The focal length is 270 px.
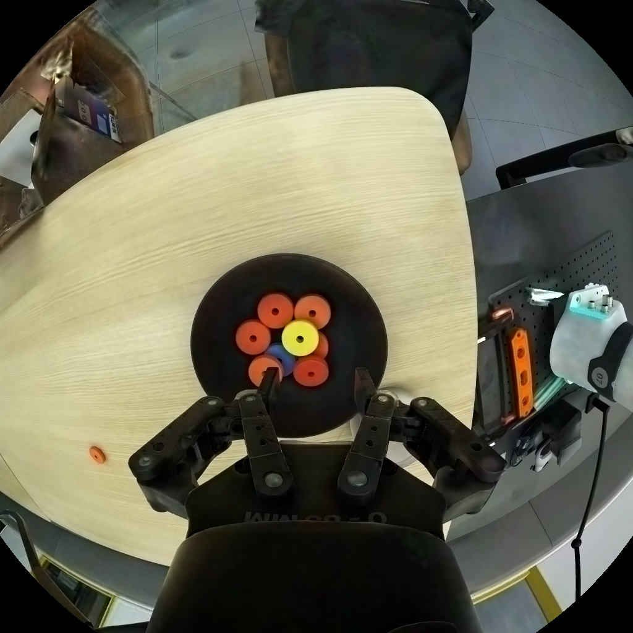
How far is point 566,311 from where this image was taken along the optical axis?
305mm

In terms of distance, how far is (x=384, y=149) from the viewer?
0.780 feet

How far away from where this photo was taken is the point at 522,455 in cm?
40.8

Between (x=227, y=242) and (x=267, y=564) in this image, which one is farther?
(x=227, y=242)

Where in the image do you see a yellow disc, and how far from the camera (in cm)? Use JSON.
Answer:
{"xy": [291, 330], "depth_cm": 25.6}

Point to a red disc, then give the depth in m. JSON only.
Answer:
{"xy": [268, 315], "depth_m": 0.262}

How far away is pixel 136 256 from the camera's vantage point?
256mm

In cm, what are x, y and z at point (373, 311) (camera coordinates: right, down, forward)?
(4.8, -0.4, 22.0)

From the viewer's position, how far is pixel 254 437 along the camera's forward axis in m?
0.088

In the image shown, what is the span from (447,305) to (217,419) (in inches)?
10.44

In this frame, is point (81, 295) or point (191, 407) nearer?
point (191, 407)

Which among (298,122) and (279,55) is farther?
(279,55)

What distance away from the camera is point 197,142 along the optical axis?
0.229m

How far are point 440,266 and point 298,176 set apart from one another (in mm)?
180

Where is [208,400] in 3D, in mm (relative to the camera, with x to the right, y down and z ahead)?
(-53, 41, 117)

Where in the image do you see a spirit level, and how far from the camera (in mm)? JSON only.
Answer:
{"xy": [517, 335], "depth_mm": 344}

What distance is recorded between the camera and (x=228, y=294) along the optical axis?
241mm

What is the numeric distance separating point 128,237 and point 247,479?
0.999 feet

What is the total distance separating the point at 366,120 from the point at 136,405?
0.466 metres

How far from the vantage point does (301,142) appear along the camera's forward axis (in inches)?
9.25
